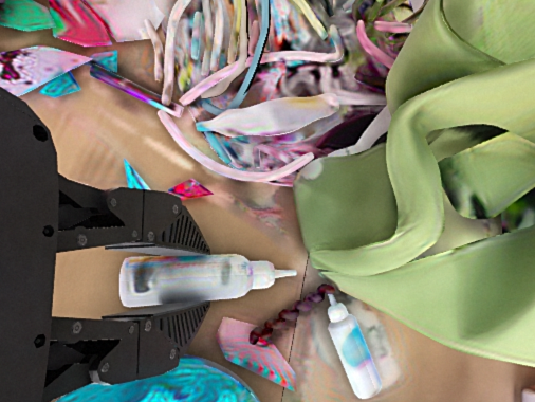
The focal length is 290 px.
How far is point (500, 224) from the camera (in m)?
0.355
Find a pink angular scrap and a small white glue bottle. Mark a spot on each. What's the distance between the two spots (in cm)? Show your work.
Pink angular scrap: pixel (262, 365), depth ≈ 22.0 cm
Small white glue bottle: pixel (343, 332), depth ≈ 22.8 cm
Offset across the image ≈ 6.5 cm
Depth offset = 22.8 − 22.0 = 0.8 cm
Total distance = √(offset across the image² + depth offset²) = √(6.5² + 0.8²) = 6.5 cm
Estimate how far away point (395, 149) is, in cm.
13.3
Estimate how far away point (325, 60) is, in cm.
23.3
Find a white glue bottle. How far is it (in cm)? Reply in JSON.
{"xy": [215, 280], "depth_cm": 18.9}
